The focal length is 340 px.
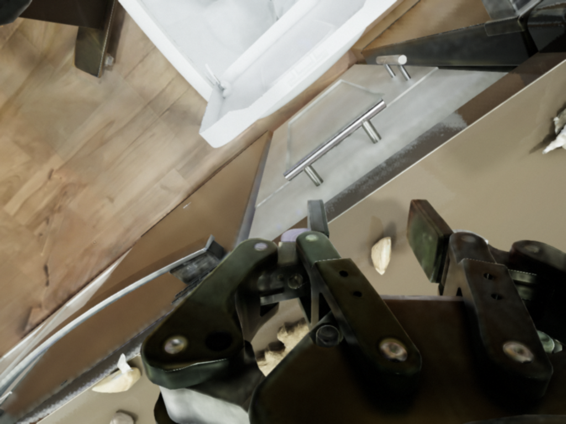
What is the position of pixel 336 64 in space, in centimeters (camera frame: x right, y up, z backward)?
(16.5, 45.6, -105.4)

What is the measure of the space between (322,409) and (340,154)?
36.7 centimetres

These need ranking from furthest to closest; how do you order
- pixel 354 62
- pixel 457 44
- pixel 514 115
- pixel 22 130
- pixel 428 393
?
pixel 22 130 → pixel 354 62 → pixel 457 44 → pixel 514 115 → pixel 428 393

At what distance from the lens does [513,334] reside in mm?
74

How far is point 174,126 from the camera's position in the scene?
1145 millimetres

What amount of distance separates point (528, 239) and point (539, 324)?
18.8 cm

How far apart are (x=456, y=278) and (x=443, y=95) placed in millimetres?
282

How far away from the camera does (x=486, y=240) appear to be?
128 millimetres

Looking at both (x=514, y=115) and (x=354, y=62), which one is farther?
(x=354, y=62)

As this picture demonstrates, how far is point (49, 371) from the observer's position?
566 mm

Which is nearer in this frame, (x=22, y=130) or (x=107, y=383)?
(x=107, y=383)

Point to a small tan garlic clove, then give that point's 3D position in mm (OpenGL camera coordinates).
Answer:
(380, 259), at (71, -35, -251)

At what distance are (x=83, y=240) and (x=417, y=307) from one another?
4.886 feet

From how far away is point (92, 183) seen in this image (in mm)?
1237

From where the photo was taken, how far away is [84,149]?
118.6cm

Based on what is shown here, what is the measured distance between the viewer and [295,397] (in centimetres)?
6.9

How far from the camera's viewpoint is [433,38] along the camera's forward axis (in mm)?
407

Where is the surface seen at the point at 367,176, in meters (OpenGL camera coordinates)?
(0.069, 0.029, -0.281)
